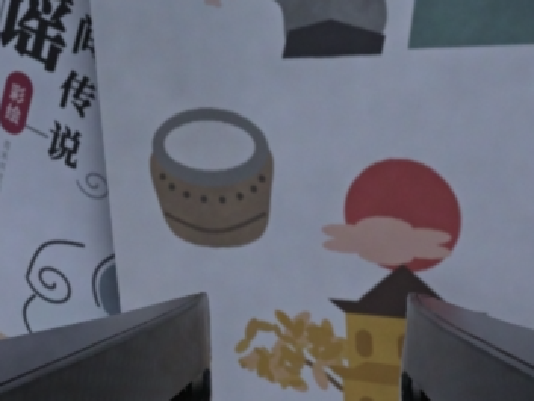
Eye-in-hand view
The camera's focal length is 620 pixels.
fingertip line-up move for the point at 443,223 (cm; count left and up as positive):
[-3.0, 0.1]
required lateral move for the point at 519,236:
right
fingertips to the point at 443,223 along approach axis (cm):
4.4
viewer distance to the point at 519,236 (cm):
12.9
